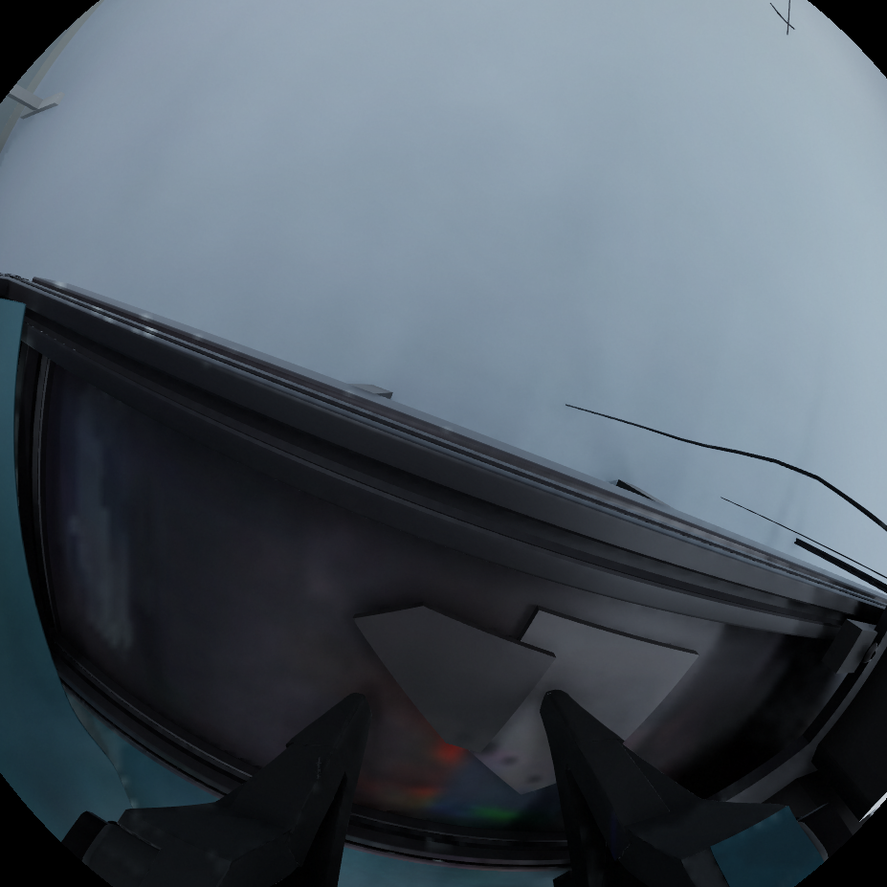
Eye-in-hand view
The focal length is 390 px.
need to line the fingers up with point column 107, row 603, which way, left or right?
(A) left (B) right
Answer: A
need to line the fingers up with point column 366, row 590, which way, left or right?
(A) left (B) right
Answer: A
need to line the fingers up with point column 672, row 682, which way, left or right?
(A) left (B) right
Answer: B
